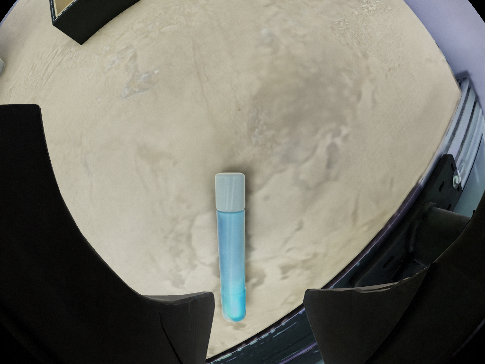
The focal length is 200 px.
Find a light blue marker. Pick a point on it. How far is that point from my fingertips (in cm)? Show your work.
Where the fingertips would meet: pixel (262, 288), depth ≈ 9.8 cm
Light blue marker: pixel (234, 231), depth ≈ 13.1 cm
Ahead = object depth − fingertip depth = 13.1 − 9.8 = 3.3 cm
Right of the fingertips ≈ -1.6 cm
Down from the fingertips ≈ -2.5 cm
Distance = √(ahead² + right² + down²) = √(3.3² + (-1.6)² + (-2.5)²) = 4.4 cm
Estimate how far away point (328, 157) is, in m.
0.150
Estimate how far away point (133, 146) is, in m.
0.139
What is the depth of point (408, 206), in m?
0.157
